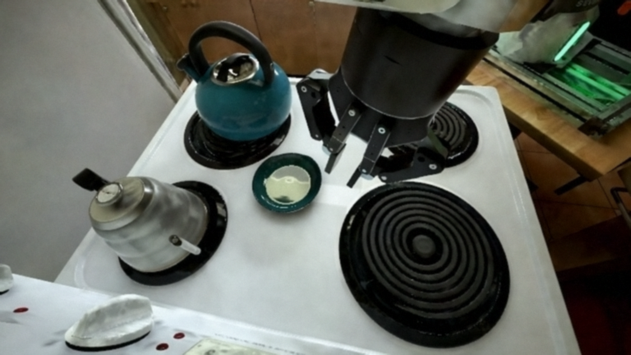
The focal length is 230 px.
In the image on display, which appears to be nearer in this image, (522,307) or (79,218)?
(522,307)

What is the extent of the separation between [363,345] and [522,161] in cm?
167.2

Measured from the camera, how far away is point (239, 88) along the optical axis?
1.398 ft

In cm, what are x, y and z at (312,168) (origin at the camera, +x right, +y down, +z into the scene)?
(-0.5, -1.8, 44.8)

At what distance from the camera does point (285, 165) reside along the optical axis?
0.463 m

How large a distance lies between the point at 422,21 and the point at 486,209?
393 millimetres

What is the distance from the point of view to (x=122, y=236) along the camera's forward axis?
0.993 ft

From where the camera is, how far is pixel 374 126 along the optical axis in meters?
0.181

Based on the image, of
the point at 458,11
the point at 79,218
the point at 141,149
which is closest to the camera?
the point at 458,11

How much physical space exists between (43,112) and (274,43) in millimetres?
1452

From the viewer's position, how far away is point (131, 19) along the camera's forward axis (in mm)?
699

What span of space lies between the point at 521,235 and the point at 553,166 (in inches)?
59.63

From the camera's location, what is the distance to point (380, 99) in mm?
133

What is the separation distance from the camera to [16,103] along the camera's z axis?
1.529 feet

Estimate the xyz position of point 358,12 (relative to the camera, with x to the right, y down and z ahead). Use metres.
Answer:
(0.022, -0.085, 0.122)

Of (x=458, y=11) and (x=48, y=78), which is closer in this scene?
(x=458, y=11)

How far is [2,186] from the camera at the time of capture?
0.460 m
